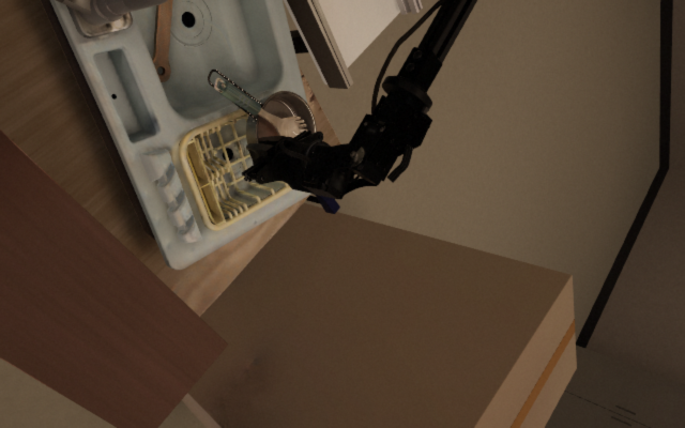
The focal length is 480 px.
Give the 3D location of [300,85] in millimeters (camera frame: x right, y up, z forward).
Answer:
(-59, 180, 667)

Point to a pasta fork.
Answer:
(289,126)

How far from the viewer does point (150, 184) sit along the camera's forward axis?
54.3 cm

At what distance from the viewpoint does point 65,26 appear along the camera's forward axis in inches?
17.99

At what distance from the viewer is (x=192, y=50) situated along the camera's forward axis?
1.992ft

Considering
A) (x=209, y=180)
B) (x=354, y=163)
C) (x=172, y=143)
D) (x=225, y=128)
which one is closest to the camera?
(x=354, y=163)

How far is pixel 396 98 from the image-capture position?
440 mm

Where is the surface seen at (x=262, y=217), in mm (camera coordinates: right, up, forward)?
(-111, -5, 665)

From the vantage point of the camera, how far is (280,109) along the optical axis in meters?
0.606

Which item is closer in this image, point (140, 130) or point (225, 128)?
point (140, 130)

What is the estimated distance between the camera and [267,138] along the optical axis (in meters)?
0.550

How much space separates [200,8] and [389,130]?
34.0cm

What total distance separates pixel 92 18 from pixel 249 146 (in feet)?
0.632

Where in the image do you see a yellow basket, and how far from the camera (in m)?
[213,212], 0.635 m

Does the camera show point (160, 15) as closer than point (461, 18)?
No

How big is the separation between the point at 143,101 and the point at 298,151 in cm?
18.2

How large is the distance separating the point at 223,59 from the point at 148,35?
102 mm

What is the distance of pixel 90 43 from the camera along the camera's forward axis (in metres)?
0.473

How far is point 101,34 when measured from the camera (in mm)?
472
